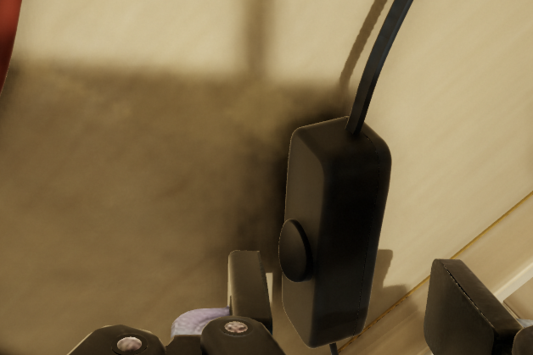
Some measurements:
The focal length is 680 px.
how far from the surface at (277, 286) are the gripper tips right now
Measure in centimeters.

1.9 cm

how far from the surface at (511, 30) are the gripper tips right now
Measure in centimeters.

7.2 cm

